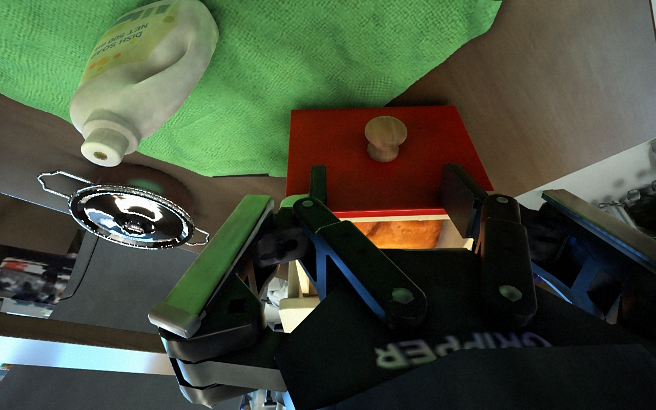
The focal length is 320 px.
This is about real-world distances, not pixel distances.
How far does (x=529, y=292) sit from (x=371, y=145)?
12.7cm

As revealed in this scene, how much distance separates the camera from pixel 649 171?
1.425m

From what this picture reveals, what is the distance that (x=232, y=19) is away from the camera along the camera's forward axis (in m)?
0.175

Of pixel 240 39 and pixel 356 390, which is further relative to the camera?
pixel 240 39

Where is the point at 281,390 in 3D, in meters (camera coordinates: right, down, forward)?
(-0.011, 0.045, 0.077)

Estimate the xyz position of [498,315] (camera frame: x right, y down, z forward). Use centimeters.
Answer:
(3.9, 2.5, 7.3)

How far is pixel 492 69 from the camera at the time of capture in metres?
0.207

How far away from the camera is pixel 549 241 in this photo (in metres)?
0.118

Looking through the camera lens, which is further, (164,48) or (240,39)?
(240,39)

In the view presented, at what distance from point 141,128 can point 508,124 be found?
0.807 ft

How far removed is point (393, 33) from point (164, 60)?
0.404 ft

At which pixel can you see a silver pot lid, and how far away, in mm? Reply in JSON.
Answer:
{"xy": [134, 223], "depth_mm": 280}

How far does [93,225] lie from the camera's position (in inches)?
11.44

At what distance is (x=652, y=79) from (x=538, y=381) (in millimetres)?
283

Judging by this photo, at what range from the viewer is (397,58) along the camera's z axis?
19.7 cm

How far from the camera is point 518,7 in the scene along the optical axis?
0.176 metres

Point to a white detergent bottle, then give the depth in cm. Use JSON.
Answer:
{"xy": [108, 105], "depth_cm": 12.4}

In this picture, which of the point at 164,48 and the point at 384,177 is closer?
the point at 164,48

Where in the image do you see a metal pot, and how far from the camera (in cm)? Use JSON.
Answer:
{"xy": [150, 185], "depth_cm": 26.2}

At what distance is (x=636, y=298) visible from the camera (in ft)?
0.263
